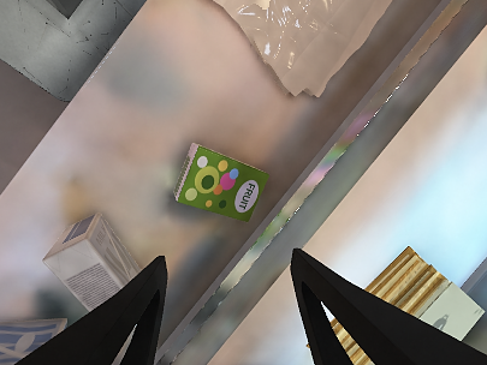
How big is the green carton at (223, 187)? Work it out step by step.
Physical size ≈ 9.5 cm
Edges: (181, 170), (258, 201)
Size in pixels = sqrt((258 - 181)^2 + (201 - 170)^2) = 83 px
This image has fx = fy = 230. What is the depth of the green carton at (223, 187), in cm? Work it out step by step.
Depth = focal length * physical size / size in pixels = 230 * 9.5 / 83 = 26.3 cm
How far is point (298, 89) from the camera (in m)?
0.277
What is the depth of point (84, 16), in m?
0.609
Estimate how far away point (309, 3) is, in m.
0.249
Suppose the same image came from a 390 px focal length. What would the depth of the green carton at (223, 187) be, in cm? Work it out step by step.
Depth = focal length * physical size / size in pixels = 390 * 9.5 / 83 = 44.6 cm
